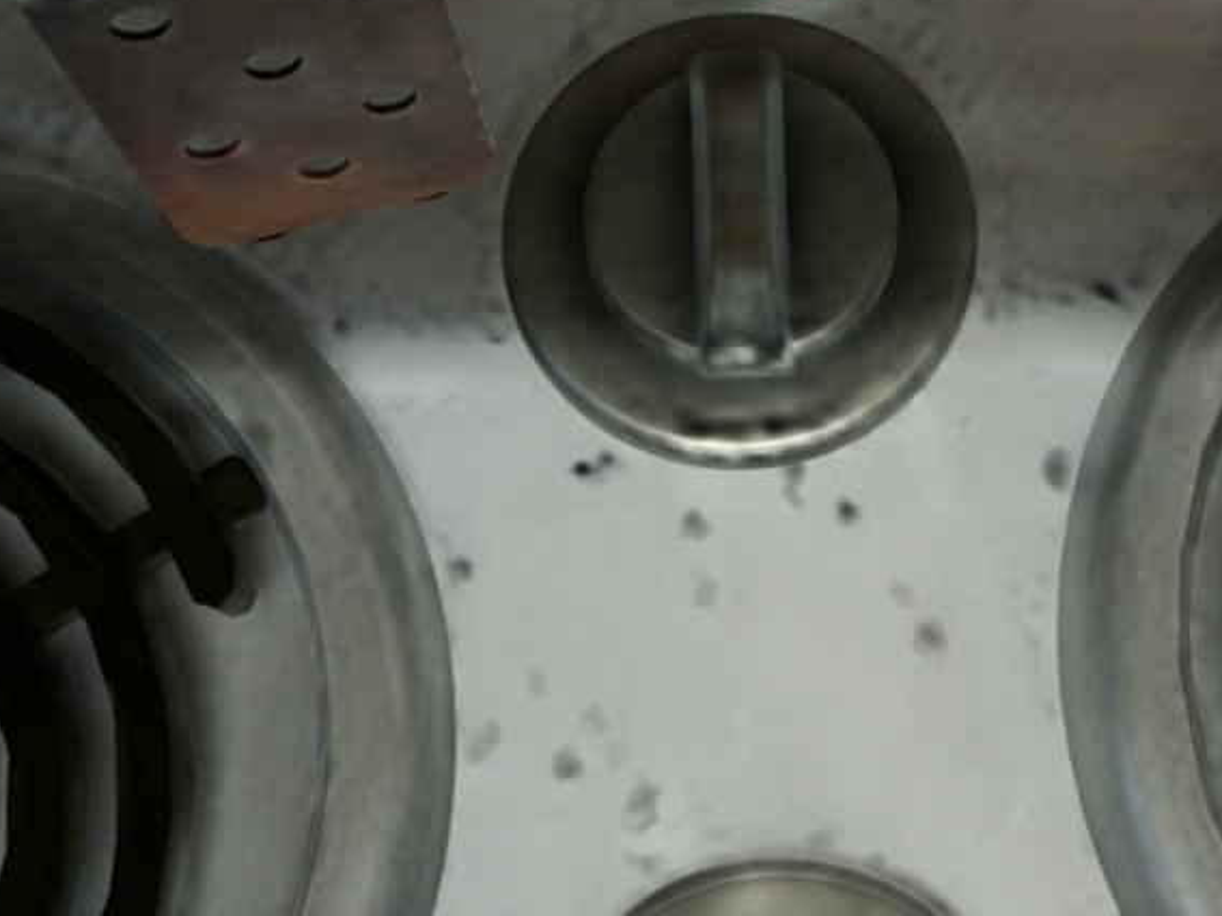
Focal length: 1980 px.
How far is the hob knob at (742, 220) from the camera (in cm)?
21.9
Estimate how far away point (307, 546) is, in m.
0.208
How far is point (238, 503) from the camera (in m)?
0.207
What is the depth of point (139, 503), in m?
0.214
